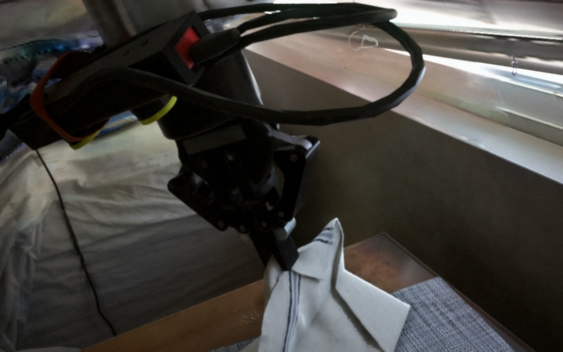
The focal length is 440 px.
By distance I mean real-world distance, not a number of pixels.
The distance of pixel (3,300) from pixel (43,336) is about 0.096 meters.
In camera coordinates, pixel (462,211) has a depth of 0.531 meters.
Weighing pixel (89,265) against pixel (165,97) for camera distance, the nearer is pixel (165,97).
The range from the camera to pixel (43,336) is 0.660 meters.
